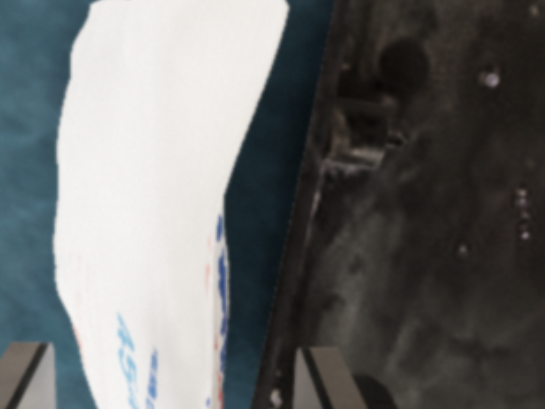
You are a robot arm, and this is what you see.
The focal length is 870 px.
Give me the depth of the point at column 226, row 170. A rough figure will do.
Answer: Somewhere near 4 in.
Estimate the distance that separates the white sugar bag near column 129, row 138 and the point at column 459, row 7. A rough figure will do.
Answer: Approximately 5 in.
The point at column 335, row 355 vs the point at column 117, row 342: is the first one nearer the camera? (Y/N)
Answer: Y
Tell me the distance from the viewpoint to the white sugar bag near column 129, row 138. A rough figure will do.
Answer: I'd say 7 in.
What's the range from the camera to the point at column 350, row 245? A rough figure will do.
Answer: That's 11 in.
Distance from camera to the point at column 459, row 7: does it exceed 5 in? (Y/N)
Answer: Y
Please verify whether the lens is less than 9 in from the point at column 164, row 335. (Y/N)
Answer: Y
